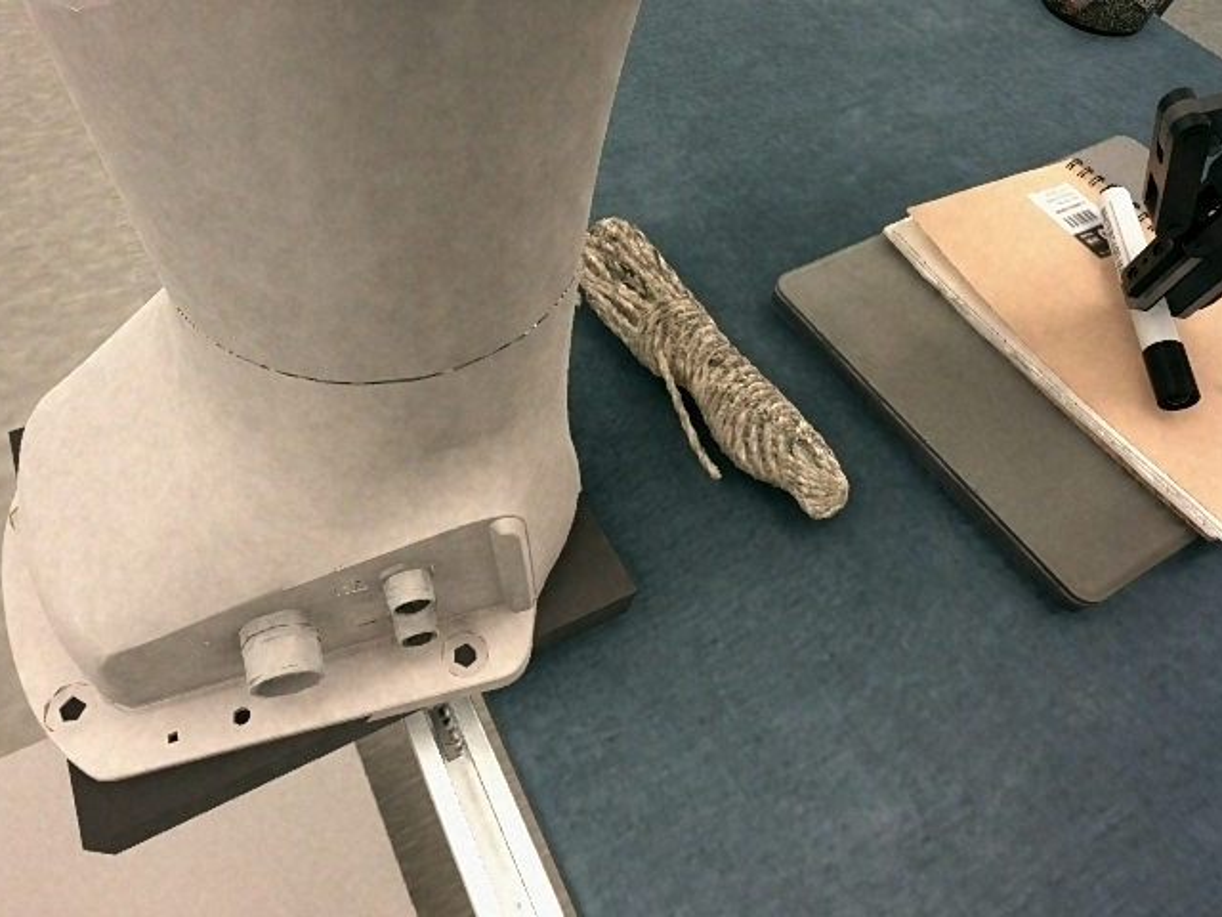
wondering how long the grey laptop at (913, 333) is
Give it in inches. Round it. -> My estimate is 8 inches.
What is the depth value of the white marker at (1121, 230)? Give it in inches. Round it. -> Close to 16 inches.
